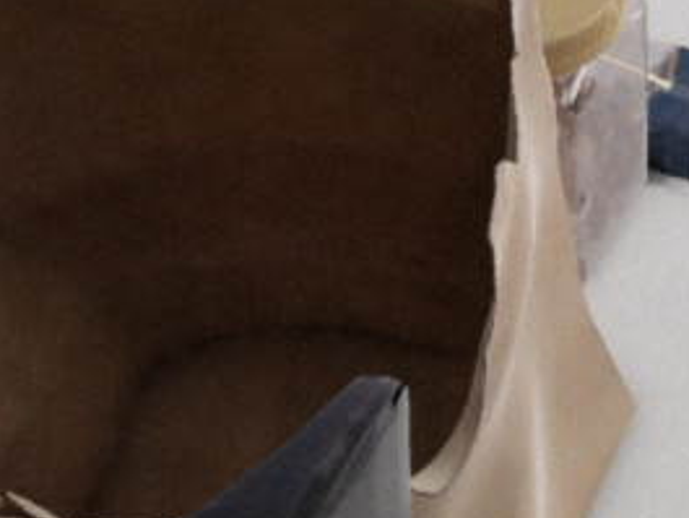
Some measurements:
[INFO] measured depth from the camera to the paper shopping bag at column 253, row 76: 39 centimeters.
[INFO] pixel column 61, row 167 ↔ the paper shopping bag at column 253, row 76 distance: 8 centimeters.
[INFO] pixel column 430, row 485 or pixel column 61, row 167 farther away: Pixel column 61, row 167.
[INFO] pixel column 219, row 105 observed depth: 40 centimeters.
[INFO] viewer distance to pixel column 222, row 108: 40 centimeters.
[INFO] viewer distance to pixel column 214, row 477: 48 centimeters.
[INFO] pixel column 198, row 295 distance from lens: 50 centimeters.
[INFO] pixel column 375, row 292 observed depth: 48 centimeters.
